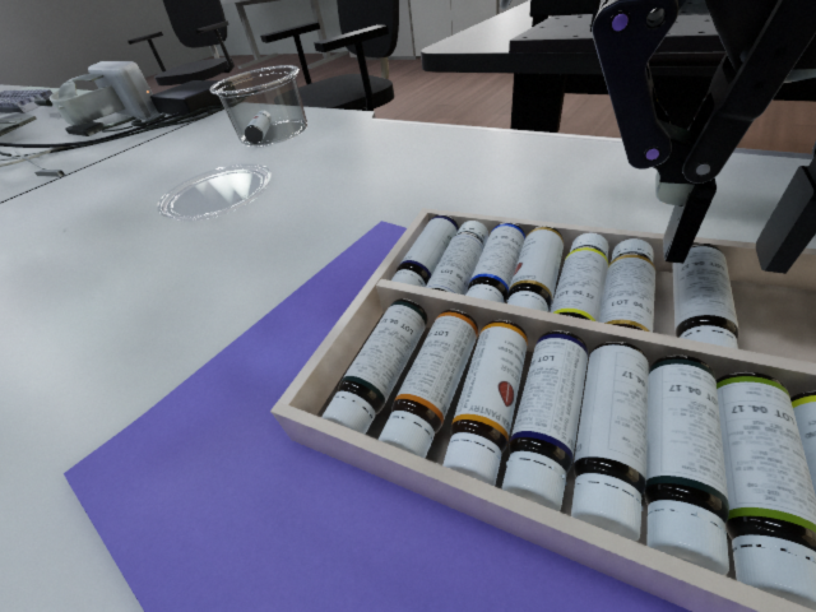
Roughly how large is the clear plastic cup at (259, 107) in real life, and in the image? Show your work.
Physical span ≈ 9.7 cm
Edge pixels: (228, 115), (300, 97)
Apparent span = √((300 − 228)² + (115 − 97)²) = 74 px
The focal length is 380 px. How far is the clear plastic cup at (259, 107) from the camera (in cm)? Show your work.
Depth = focal length × physical span ÷ apparent span = 380 × 9.7 ÷ 74 = 49.8 cm
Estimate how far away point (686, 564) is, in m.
0.110
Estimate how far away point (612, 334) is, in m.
0.172
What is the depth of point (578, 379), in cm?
16.3
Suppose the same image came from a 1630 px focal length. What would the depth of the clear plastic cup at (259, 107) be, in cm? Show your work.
Depth = focal length × physical span ÷ apparent span = 1630 × 9.7 ÷ 74 = 213.7 cm
